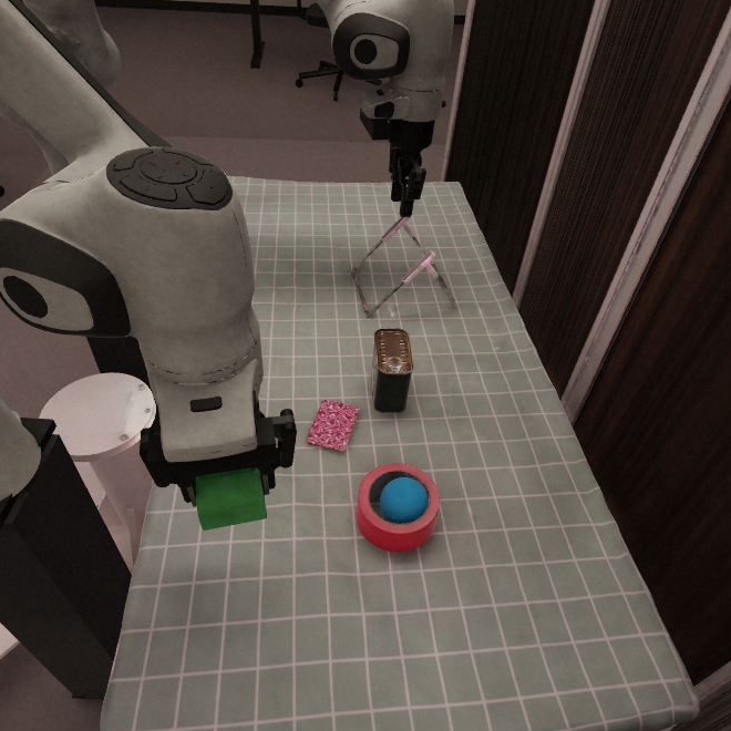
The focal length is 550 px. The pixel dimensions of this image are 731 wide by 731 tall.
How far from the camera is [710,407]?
0.81 m

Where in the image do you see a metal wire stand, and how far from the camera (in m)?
(434, 273), 0.960 m

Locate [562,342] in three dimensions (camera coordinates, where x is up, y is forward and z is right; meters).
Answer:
(0.049, 1.203, 0.427)

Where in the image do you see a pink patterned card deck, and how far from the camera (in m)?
(332,413), 0.825 m

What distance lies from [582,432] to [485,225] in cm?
75.9

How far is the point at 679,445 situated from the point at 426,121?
65.2cm

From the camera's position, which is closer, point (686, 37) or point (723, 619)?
point (686, 37)

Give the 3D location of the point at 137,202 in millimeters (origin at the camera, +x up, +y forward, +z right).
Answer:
(91, 309, -127)

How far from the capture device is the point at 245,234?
1.172 ft

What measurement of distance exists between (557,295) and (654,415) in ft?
1.34

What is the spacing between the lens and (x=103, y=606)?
0.96 m

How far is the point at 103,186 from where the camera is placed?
31.4cm

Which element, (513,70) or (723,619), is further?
(513,70)

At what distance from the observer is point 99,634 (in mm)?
947

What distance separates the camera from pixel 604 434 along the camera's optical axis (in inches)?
41.34

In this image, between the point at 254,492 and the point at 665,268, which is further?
the point at 665,268

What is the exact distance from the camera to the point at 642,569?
1.02 metres

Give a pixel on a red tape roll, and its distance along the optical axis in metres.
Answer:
(378, 479), 0.706 metres

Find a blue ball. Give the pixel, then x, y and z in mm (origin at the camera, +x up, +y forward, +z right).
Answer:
[401, 506], at (-170, 665, 43)

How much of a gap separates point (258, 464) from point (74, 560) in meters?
0.60

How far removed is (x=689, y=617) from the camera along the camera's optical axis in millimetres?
937
